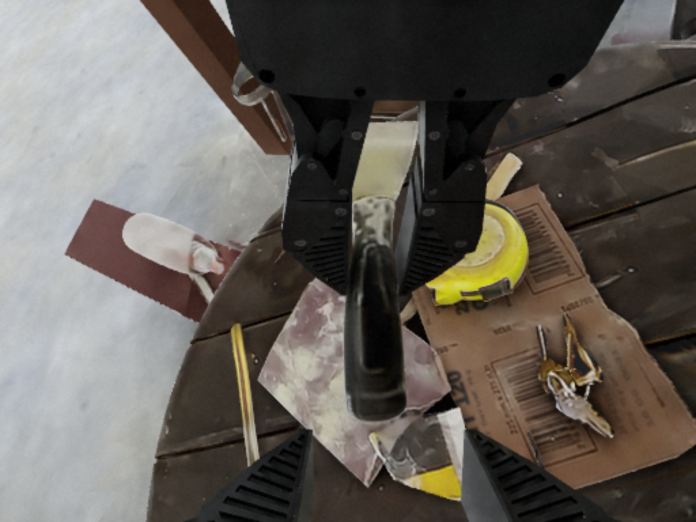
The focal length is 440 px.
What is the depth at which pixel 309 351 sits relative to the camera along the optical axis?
0.373 meters

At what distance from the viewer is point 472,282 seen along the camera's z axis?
32.6 centimetres

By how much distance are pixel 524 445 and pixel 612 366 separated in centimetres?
8.1

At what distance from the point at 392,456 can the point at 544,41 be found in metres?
0.300

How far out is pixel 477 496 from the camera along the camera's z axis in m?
0.135

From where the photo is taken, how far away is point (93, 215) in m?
1.102

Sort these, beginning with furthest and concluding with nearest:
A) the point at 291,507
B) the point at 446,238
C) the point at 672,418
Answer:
the point at 672,418
the point at 446,238
the point at 291,507

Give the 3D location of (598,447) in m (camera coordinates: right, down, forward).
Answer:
(0.162, 0.121, 0.287)

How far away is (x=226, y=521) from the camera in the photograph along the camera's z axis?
4.32 inches

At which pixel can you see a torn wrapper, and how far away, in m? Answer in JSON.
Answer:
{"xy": [430, 454], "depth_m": 0.319}

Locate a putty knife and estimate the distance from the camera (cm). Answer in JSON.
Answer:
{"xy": [366, 325], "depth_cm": 20.3}

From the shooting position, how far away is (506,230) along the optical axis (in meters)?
0.335

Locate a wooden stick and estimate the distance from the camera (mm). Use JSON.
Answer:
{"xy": [496, 185], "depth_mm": 398}

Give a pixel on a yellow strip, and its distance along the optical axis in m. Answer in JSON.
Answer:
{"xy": [250, 451], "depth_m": 0.377}

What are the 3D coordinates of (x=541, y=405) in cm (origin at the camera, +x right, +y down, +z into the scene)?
(13.4, 10.0, 30.7)

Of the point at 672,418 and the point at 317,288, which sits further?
the point at 317,288

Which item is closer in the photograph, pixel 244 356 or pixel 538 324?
pixel 538 324

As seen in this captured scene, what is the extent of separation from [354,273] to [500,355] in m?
0.168

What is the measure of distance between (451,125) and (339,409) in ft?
0.881

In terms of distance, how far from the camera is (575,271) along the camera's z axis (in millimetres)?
340

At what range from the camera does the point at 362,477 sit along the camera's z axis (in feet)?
1.080
